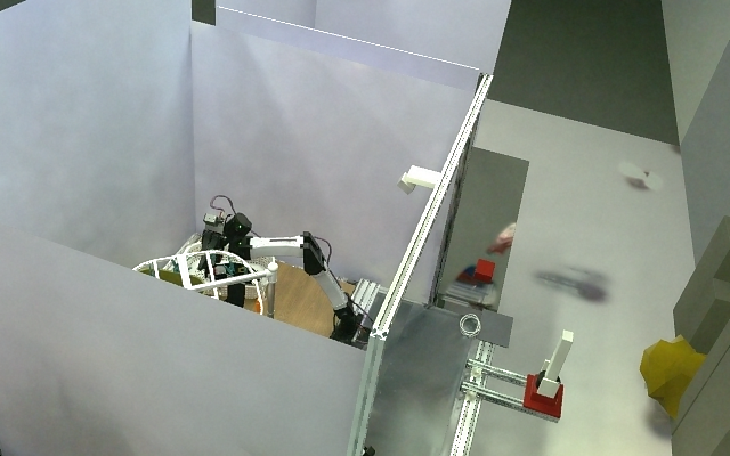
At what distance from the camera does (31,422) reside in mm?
1992

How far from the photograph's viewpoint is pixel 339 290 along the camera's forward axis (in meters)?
2.543

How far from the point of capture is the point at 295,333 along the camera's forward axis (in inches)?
55.77

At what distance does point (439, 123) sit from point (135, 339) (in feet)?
4.310

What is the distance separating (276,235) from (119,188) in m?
0.767

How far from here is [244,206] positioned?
2918 millimetres

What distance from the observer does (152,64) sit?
2.332m

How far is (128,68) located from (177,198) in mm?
709

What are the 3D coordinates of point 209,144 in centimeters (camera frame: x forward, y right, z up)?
(278.4, -61.2, 33.0)

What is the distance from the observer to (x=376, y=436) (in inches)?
91.89

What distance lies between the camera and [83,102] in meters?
2.035

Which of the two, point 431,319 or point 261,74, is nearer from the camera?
point 261,74

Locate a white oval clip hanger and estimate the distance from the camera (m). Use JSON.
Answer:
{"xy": [181, 269], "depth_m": 2.107}

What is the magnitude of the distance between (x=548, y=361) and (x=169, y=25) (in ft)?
5.680

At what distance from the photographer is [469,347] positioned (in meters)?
2.704

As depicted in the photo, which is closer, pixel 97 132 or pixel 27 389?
pixel 27 389

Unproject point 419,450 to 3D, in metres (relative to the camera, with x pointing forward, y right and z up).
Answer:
(2.309, 0.177, -0.727)
